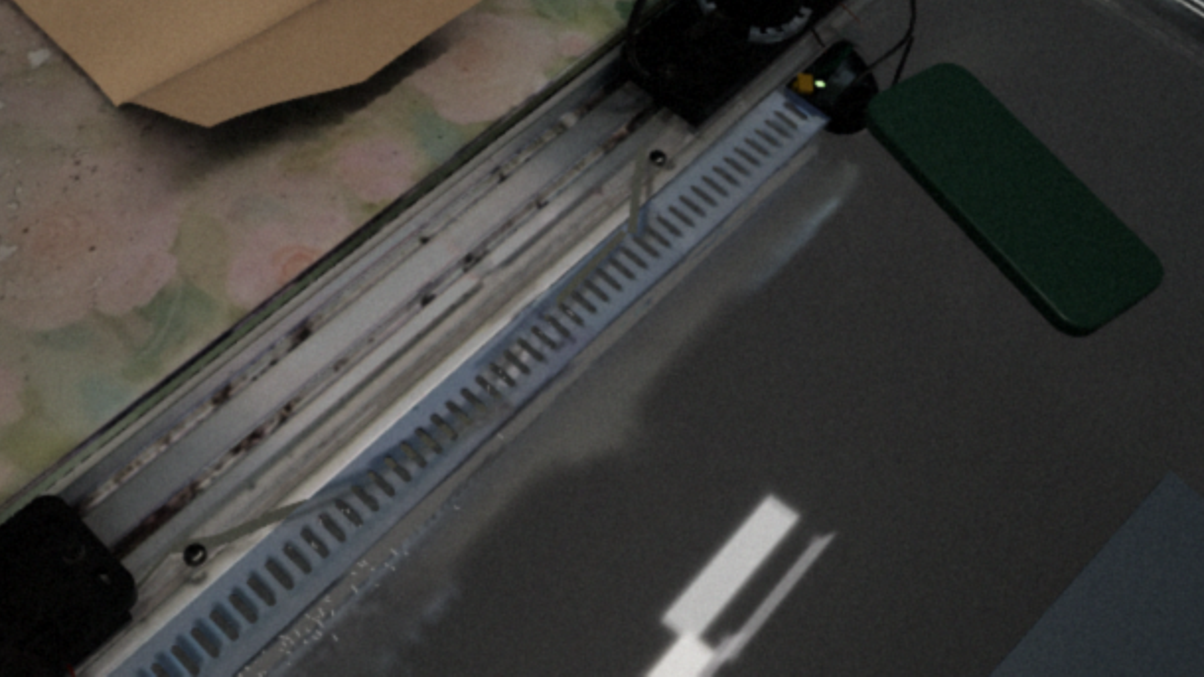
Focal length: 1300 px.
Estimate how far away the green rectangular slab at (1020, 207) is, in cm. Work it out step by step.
True size: about 20.0 cm
Opposite edges: (896, 83), (1124, 311)
Apparent size = sqrt((1124 - 896)^2 + (311 - 83)^2) = 322 px
Depth = focal length * true size / apparent size = 1300 * 20.0 / 322 = 80.7 cm
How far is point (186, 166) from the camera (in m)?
0.76
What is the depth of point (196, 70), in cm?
77.6
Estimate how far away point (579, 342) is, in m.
0.72
